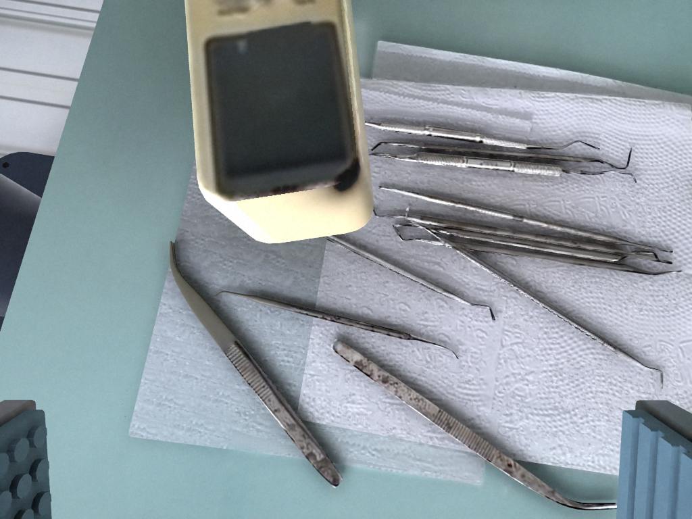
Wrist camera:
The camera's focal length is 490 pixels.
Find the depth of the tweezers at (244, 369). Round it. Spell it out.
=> Ten inches
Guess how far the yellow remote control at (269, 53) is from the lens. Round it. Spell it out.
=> Five inches
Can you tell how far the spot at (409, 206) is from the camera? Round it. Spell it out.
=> Eleven inches
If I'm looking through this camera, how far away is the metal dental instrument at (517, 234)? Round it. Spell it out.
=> Eleven inches
